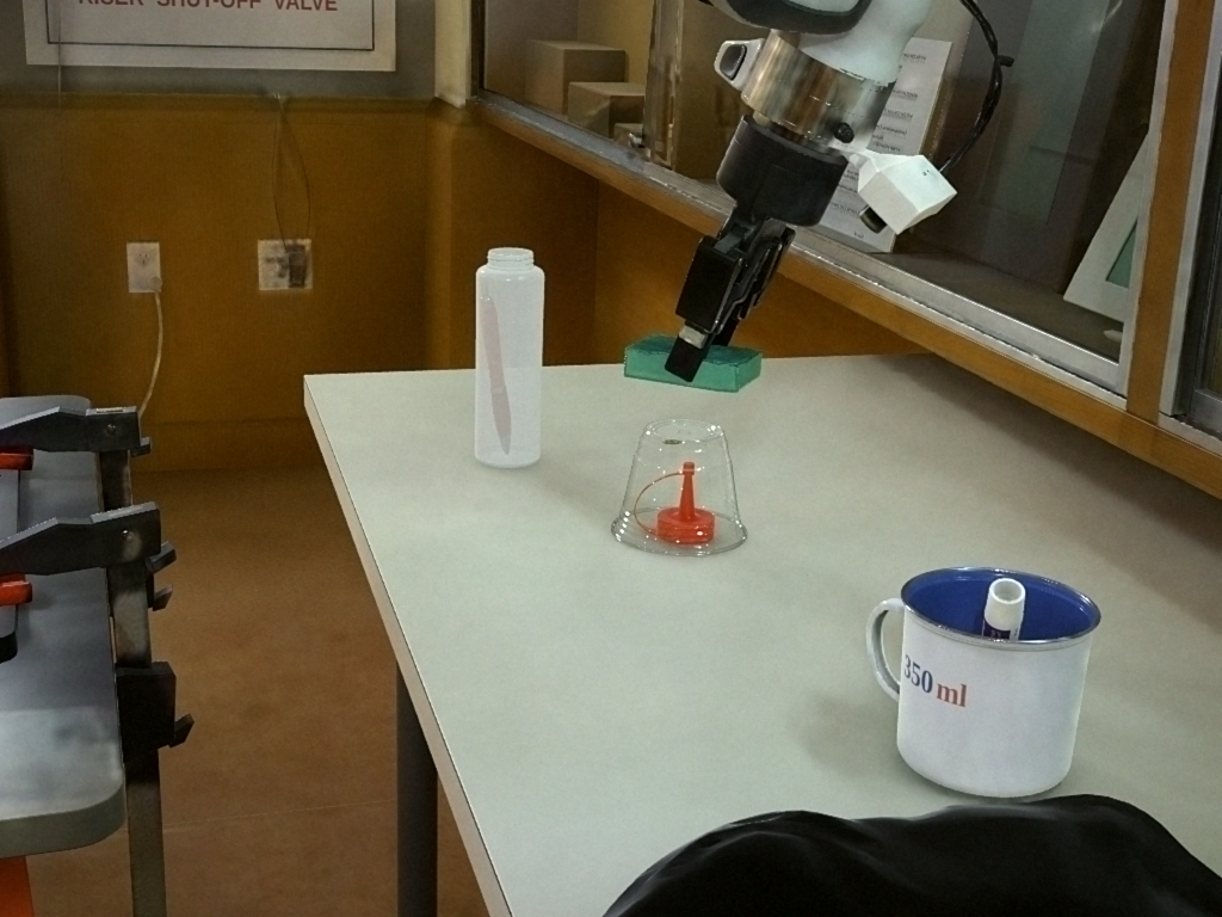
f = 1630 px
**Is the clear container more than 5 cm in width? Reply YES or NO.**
YES.

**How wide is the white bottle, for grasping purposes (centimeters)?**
5.1

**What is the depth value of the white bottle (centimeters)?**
125.4

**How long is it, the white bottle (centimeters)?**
17.2

